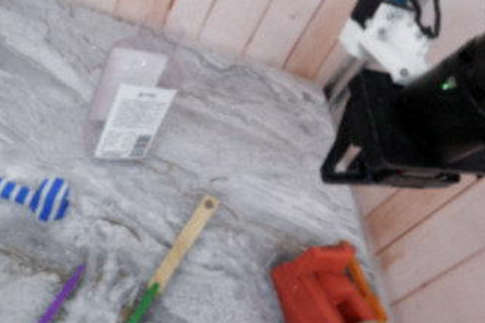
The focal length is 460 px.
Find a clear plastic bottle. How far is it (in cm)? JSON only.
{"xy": [130, 72], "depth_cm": 35.3}
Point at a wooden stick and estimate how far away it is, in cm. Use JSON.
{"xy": [156, 282], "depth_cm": 36.1}
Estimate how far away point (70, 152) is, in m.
0.42
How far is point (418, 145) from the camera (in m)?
0.28
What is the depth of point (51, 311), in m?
0.32
